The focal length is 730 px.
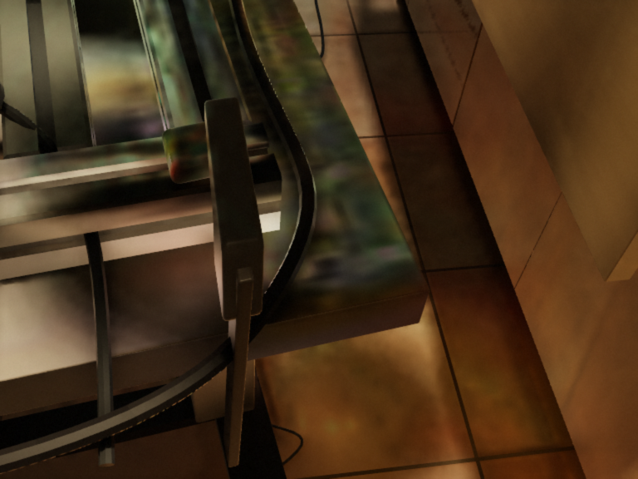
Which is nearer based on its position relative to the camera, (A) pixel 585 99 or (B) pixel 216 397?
(A) pixel 585 99

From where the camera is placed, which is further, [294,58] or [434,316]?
[434,316]

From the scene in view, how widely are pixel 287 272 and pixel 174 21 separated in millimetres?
174

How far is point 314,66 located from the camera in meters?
0.458

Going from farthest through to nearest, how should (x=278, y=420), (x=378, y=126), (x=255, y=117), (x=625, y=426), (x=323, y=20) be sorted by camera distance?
(x=323, y=20), (x=378, y=126), (x=278, y=420), (x=625, y=426), (x=255, y=117)

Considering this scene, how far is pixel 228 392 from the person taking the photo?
1.160 feet

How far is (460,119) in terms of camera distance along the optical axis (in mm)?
1401

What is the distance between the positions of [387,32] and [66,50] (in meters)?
1.478

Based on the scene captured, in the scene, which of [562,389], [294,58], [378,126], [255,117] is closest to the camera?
[255,117]

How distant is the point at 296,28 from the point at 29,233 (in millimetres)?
238

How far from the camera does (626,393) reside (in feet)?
2.945

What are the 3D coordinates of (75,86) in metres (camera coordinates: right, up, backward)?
(-0.123, 0.077, -0.369)

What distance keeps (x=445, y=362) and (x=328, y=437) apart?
23.7 centimetres

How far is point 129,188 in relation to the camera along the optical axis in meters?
0.327

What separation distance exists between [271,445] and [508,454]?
0.383 m

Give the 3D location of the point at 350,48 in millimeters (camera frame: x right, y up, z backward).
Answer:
(75, 449, -1727)

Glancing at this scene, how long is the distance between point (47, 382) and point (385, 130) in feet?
4.255

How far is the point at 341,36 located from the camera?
175.5 cm

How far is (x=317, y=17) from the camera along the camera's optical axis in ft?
5.883

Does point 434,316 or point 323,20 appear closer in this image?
point 434,316

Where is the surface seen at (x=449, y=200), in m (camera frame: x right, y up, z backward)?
(0.257, 0.076, -1.441)

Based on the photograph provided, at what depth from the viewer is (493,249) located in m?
1.371

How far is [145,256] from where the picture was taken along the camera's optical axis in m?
0.356
